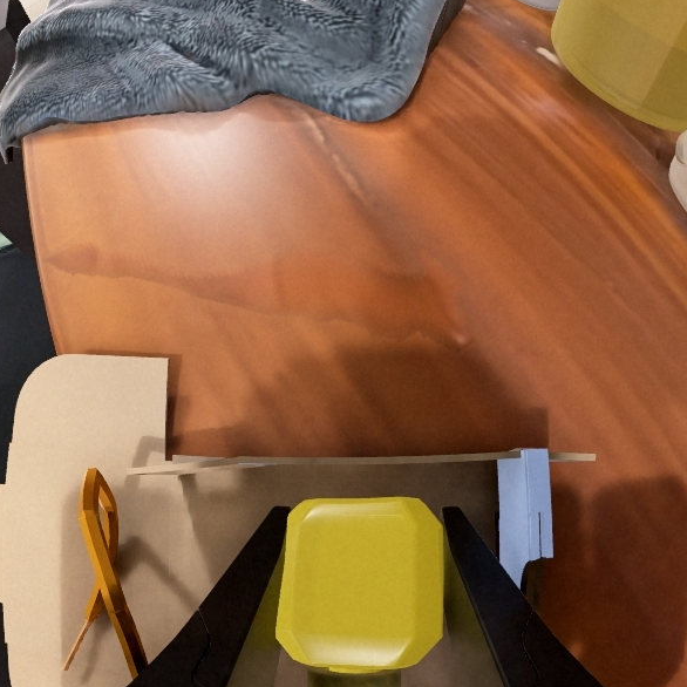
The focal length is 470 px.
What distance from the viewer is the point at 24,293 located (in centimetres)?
74.9

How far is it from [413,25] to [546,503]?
0.179 m

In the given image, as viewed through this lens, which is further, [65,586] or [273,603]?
[65,586]

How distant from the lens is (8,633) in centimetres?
10.3

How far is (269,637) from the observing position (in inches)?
3.15

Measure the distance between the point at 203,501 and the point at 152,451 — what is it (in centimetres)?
2.1

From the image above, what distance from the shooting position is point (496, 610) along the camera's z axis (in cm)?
7.0

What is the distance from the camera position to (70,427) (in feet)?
0.417

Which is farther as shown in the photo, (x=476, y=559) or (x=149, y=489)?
(x=149, y=489)

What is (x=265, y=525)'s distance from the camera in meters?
0.095

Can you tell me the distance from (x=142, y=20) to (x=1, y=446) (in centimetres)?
76.0

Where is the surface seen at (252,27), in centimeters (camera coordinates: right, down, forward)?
(-4.0, -13.2, 16.3)

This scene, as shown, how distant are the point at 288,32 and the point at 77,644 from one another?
0.233m

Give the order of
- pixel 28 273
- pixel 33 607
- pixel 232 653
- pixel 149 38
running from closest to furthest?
1. pixel 232 653
2. pixel 33 607
3. pixel 149 38
4. pixel 28 273

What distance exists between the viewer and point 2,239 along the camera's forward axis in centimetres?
79.5

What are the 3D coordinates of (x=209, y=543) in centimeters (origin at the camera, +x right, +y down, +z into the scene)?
(-3.8, 5.6, 12.0)

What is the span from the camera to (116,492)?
12.3 centimetres

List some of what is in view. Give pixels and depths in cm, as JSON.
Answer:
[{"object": "grey towel", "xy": [120, 53], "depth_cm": 18.0}]
